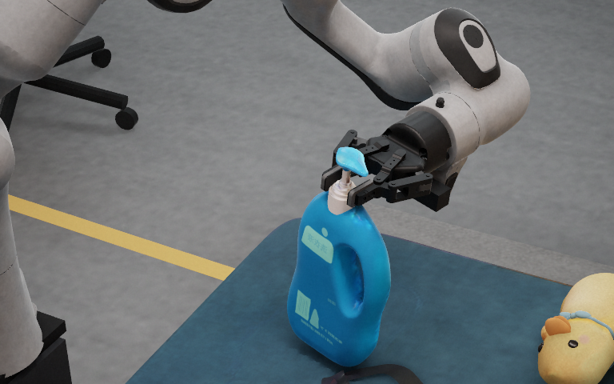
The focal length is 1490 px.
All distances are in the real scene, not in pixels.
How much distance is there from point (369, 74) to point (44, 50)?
1.500 ft

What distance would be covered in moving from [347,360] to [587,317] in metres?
0.300

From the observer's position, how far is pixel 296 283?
186.5cm

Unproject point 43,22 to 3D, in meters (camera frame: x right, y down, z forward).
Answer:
(-0.298, -0.192, 1.688)

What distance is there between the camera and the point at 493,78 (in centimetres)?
189.3

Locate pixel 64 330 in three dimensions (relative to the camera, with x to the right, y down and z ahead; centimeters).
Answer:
(-32.1, 18.2, 197.0)

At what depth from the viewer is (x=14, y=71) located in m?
1.712

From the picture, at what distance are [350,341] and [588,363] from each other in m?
0.289

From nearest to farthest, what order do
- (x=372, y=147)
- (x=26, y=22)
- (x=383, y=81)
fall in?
(x=26, y=22) < (x=372, y=147) < (x=383, y=81)

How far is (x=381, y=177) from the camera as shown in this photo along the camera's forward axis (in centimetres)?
176.8

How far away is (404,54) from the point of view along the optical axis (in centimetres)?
191.6

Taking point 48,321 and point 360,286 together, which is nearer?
point 360,286

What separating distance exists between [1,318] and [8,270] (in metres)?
0.064

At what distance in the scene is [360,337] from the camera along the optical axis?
183.0 cm

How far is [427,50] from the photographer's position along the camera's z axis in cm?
188.0

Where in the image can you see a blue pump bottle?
(335,289)

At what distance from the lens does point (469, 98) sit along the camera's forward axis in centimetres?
187.3
